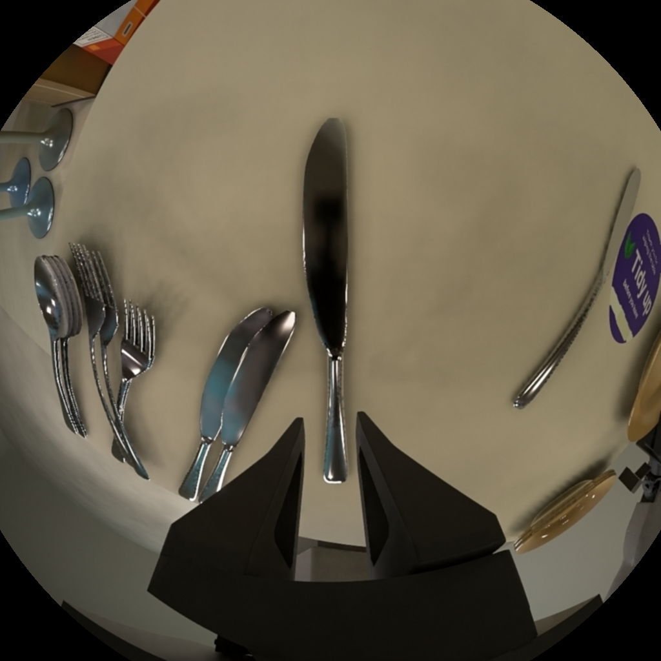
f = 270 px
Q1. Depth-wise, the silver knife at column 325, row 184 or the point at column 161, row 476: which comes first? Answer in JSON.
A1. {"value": "silver knife at column 325, row 184"}

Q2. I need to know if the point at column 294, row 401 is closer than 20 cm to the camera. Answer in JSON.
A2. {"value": true}

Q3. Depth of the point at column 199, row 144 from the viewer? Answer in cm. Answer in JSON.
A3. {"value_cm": 9.2}

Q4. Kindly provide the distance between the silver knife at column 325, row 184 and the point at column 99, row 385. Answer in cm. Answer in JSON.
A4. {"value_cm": 18.7}

